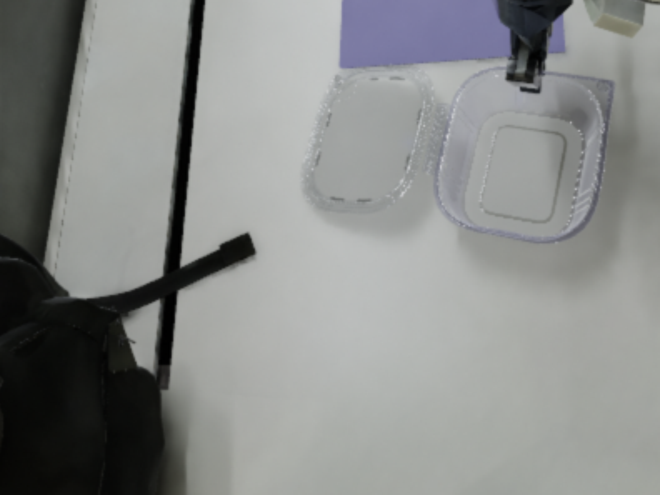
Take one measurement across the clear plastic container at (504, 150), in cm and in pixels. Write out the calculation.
Real size ≈ 17.9 cm
Edges: (428, 140), (604, 166)
Size in pixels = √((604 − 428)² + (166 − 140)²) = 178 px
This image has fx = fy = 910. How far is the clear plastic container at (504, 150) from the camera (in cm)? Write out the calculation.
Depth = focal length × real size / size in pixels = 910 × 17.9 / 178 = 91.5 cm
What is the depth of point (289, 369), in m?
0.938
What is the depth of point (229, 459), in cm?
91.4
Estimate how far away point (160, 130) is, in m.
1.097
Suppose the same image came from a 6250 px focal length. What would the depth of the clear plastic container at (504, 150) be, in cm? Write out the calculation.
Depth = focal length × real size / size in pixels = 6250 × 17.9 / 178 = 628.5 cm
